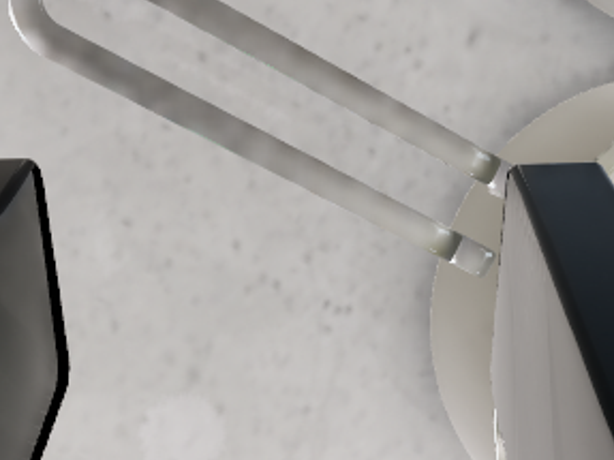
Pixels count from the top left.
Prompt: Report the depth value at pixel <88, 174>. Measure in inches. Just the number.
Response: 12.6

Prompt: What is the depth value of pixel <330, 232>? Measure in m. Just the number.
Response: 0.333

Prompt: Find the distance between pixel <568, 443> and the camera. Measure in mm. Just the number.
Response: 56

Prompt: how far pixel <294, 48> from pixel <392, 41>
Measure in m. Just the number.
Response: 0.116

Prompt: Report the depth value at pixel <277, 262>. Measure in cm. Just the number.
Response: 33.2

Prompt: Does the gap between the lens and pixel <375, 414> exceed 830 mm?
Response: nope

